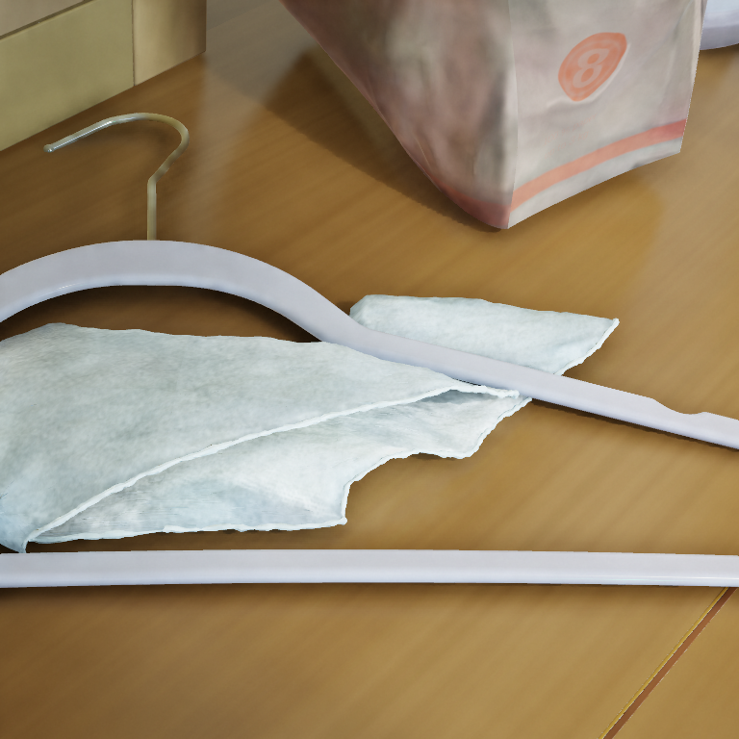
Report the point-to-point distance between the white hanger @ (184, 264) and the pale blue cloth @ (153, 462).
10.7 centimeters
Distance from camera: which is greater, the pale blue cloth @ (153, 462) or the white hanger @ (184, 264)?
the white hanger
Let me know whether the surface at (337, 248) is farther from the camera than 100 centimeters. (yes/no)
no
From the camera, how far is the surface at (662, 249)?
59.0 centimeters
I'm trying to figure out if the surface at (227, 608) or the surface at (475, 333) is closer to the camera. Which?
the surface at (227, 608)
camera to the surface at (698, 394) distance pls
52.7 centimeters
